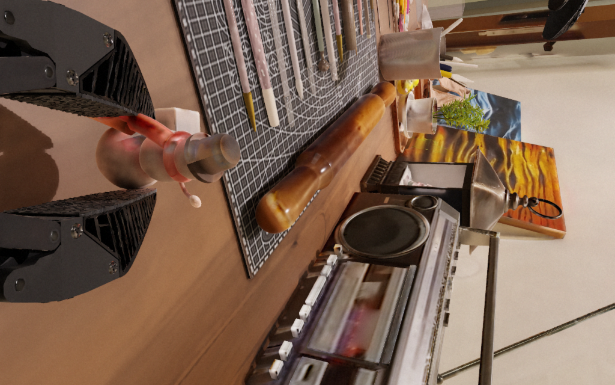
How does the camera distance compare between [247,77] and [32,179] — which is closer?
[32,179]

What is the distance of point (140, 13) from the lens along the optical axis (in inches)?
9.49

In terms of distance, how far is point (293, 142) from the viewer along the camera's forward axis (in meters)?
0.421

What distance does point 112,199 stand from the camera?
0.513ft

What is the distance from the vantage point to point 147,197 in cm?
17.6

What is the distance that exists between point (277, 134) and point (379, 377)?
0.757 ft

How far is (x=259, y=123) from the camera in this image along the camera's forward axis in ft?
1.182

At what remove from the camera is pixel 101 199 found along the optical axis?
0.512 ft

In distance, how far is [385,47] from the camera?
27.01 inches

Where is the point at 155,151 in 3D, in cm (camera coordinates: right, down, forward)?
(-6.0, -1.6, 16.3)

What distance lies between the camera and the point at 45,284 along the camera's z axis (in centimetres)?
11.2

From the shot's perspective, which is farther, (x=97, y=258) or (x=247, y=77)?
(x=247, y=77)

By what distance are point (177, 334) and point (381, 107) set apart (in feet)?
1.312

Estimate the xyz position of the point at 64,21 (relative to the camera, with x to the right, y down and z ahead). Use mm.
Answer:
(-68, -48, 117)

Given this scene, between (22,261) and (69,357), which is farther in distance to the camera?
(69,357)

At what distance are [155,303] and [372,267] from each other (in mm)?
262

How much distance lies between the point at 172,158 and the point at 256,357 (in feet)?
0.914
